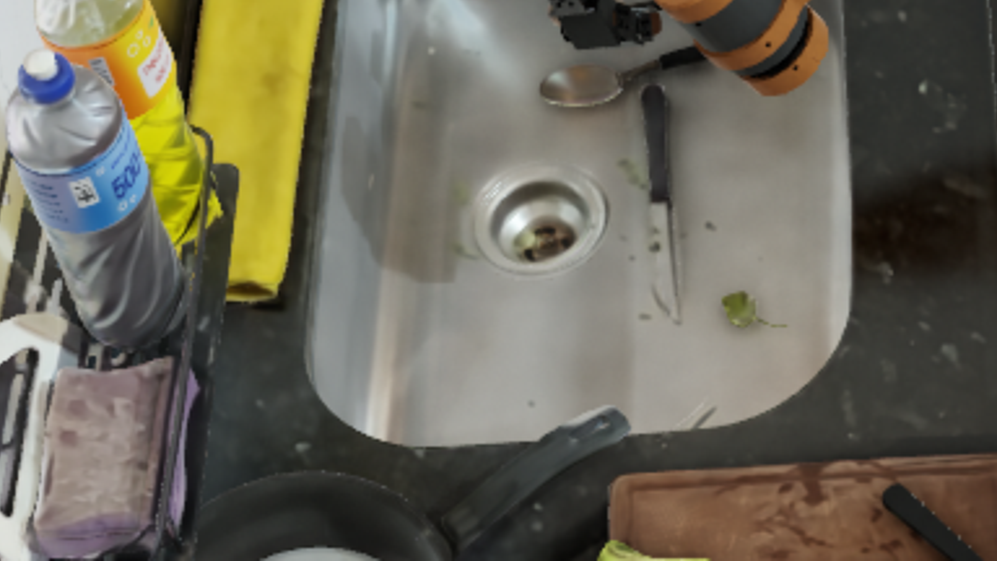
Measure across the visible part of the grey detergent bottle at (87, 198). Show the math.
Actual size ≈ 6.6 cm
Edges: (39, 219), (150, 172)
Size in the image = √((150 - 39)² + (219 - 172)²) = 121 px
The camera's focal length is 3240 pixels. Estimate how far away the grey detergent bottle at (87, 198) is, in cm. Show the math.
Distance = focal length · actual size / size in the image = 3240 · 6.6 / 121 = 176.7 cm
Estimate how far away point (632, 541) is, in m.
1.906
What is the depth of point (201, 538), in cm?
195.0
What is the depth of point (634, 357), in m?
2.207
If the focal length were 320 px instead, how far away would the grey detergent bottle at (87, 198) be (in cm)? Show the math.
Distance = focal length · actual size / size in the image = 320 · 6.6 / 121 = 17.5 cm
